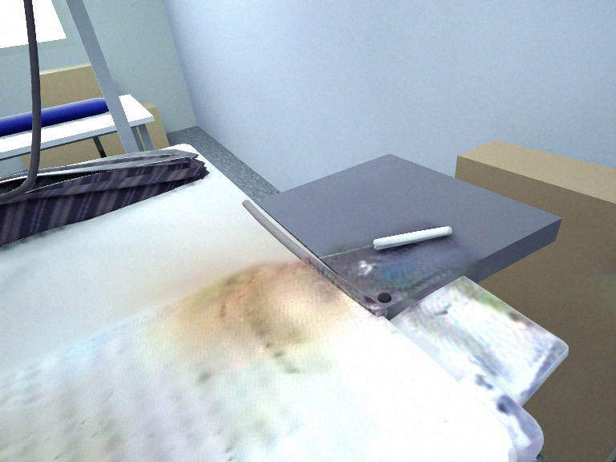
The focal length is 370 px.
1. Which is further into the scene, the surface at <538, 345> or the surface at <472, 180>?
The surface at <472, 180>.
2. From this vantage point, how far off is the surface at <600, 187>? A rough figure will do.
28 inches.
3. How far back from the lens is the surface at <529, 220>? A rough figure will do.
18 inches.
